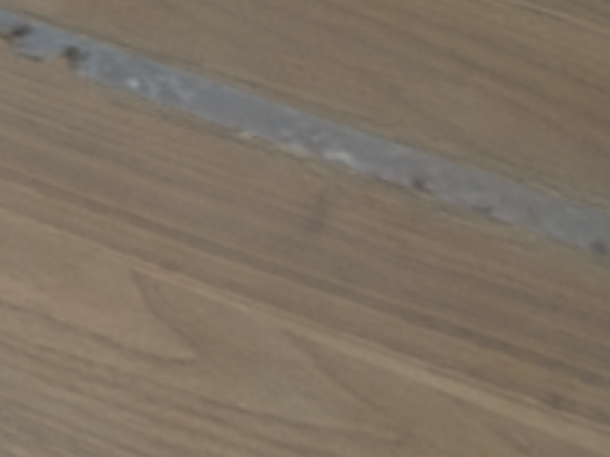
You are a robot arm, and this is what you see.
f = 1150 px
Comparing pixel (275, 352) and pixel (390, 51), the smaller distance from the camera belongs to pixel (275, 352).
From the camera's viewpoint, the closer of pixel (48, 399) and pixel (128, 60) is pixel (48, 399).
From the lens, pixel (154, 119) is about 43.3 centimetres away.
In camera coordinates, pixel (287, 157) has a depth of 43.1 centimetres.
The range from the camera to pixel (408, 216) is 42.4 centimetres.
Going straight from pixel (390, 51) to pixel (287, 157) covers 6.6 centimetres.
